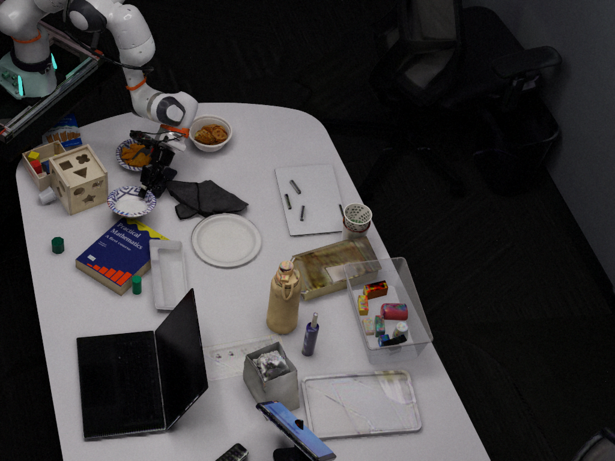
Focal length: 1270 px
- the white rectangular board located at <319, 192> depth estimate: 421 cm
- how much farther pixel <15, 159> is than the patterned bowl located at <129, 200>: 62 cm
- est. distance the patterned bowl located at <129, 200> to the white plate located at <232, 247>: 36 cm
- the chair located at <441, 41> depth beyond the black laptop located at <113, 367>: 111 cm
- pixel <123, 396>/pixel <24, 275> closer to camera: Pixel <123, 396>
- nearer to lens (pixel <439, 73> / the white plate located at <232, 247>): The white plate located at <232, 247>
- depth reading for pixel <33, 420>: 444 cm
